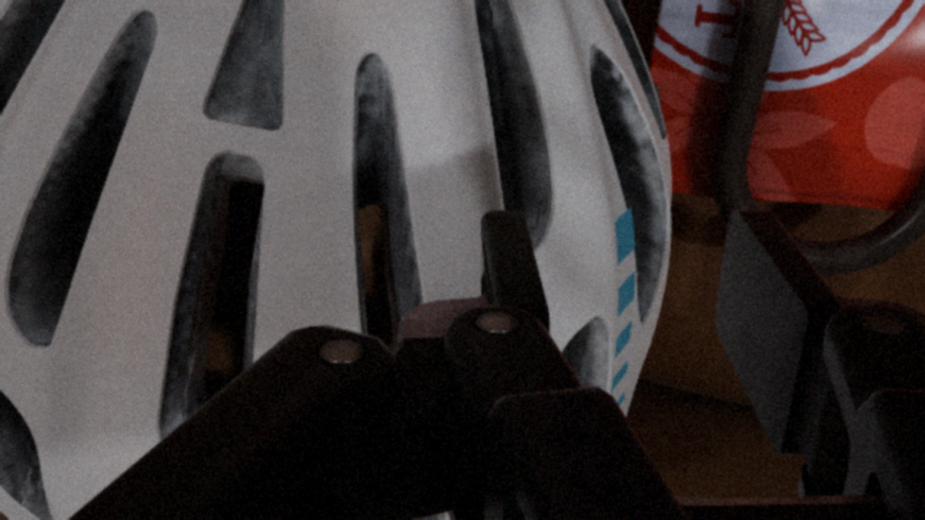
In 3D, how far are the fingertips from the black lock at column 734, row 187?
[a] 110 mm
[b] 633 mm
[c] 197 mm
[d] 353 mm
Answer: d
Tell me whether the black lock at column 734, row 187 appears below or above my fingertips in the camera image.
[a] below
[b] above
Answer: b
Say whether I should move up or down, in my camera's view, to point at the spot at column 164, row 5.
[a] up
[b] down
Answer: a
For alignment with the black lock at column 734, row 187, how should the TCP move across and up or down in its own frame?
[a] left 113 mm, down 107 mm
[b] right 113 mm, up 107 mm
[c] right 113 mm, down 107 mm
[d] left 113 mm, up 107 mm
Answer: c
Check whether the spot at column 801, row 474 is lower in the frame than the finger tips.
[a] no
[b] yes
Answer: b
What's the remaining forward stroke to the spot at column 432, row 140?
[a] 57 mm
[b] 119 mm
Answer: a
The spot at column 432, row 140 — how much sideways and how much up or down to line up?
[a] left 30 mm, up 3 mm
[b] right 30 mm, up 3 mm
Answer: a
